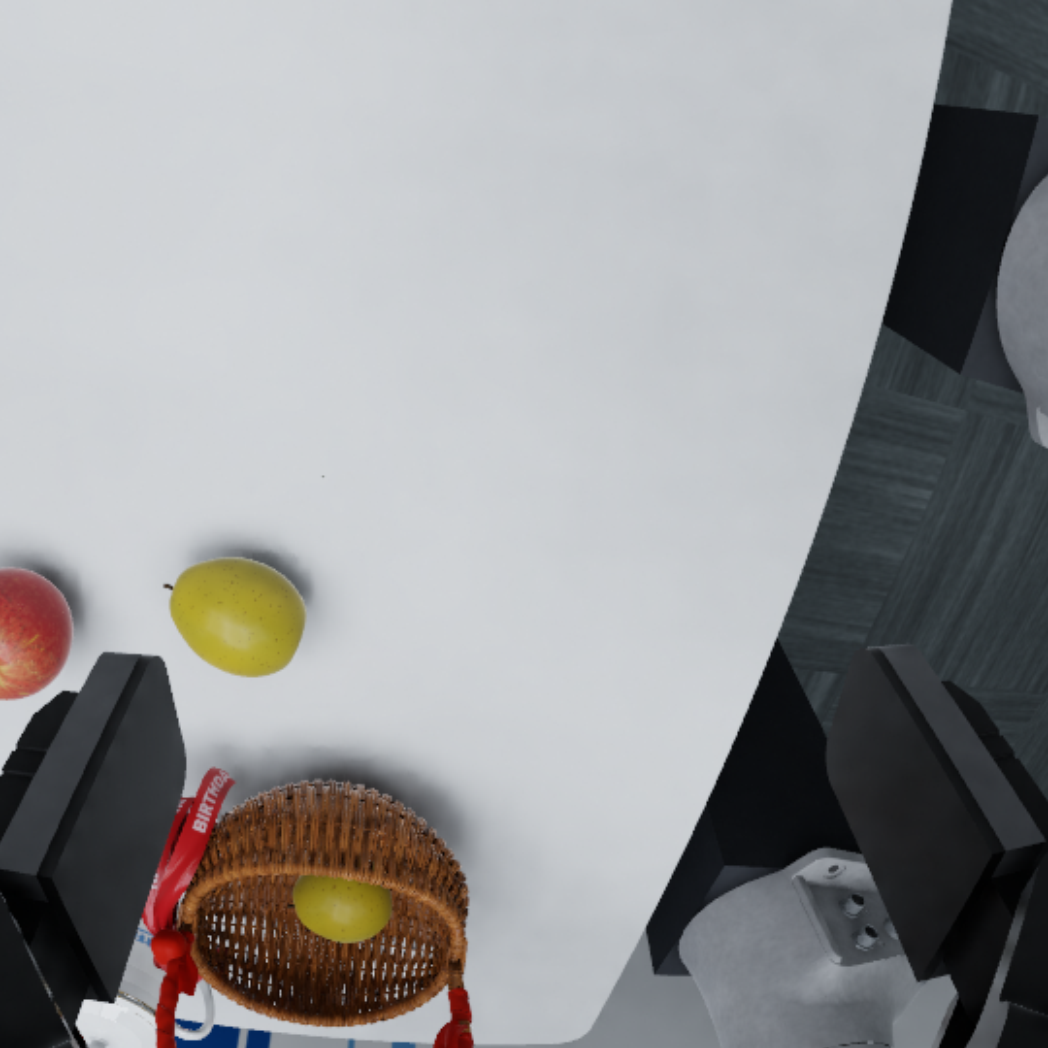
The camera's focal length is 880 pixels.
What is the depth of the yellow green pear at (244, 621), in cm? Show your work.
Real span ≈ 6.4 cm
Edges: (204, 560), (277, 671)
Span in the image = √((277 − 204)² + (671 − 560)²) = 133 px
Depth = focal length × real span / span in the image = 880 × 6.4 / 133 = 42.3 cm
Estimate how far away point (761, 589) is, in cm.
44.4
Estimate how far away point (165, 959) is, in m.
0.398
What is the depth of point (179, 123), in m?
0.362
